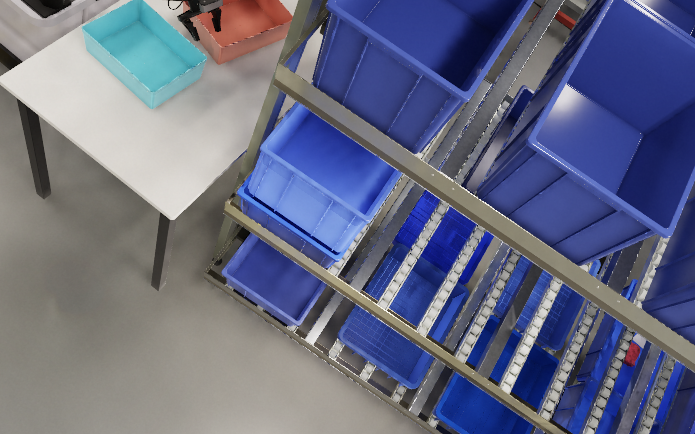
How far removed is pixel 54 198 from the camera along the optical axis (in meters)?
2.595

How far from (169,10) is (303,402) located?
1.534m

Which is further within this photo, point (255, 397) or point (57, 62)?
point (255, 397)

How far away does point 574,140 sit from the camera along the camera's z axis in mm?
1639

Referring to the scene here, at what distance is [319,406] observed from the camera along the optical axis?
2.534m

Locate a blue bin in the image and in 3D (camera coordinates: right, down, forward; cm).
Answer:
[603, 172], at (64.2, -11.2, 162.5)

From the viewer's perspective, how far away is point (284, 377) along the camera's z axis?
254.5cm

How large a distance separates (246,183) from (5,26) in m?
1.472

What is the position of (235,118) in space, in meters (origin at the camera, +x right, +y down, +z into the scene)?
(-0.372, -0.327, 2.161)

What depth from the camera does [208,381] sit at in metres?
2.450

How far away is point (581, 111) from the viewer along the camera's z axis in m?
1.675

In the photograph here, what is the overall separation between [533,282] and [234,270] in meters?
1.082

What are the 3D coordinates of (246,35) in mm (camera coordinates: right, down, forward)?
(-363, -652, 2336)

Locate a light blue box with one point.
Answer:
(161,53)

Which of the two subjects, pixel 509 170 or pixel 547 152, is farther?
pixel 509 170

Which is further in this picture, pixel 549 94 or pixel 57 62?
pixel 57 62

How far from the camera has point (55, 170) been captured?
265.0 cm

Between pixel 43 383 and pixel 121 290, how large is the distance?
1.390ft

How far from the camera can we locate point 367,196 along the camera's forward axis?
190.1 centimetres
